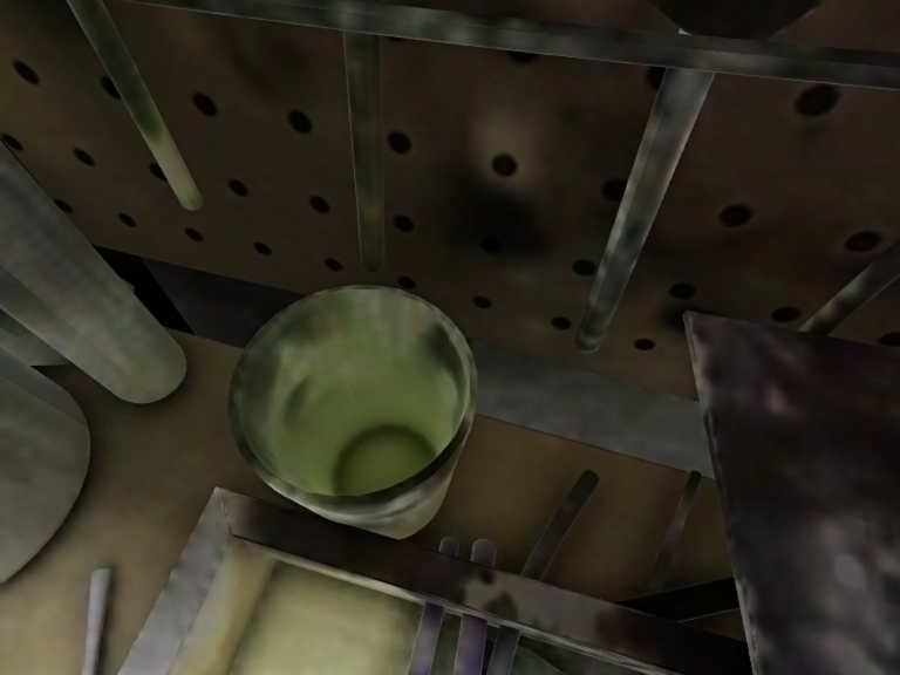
est. distance the slim bottle @ column 38, row 256 to the slim tapered stick @ column 100, row 597 (centimetres):
7.5
the small cloudy cup span across (centimetres):
3.9
